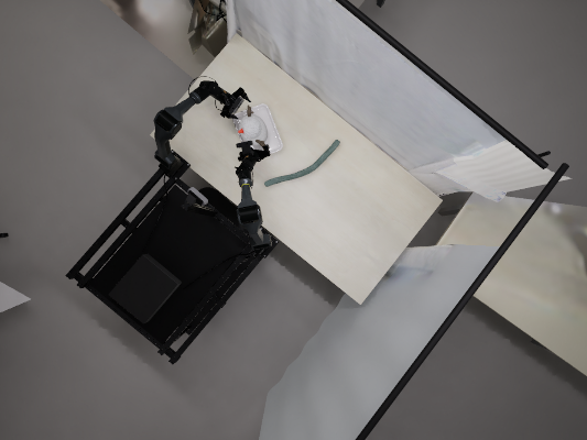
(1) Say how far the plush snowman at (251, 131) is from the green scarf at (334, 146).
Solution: 1.5 ft
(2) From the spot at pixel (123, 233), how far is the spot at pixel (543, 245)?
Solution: 7.2 ft
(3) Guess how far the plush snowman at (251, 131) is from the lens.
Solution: 6.5 ft
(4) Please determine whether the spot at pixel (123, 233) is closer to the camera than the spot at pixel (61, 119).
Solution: yes
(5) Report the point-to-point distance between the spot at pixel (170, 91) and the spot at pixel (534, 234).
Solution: 8.2 ft
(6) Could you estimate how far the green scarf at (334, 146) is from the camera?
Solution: 7.0 ft
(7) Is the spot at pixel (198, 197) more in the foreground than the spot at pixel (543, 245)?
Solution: yes
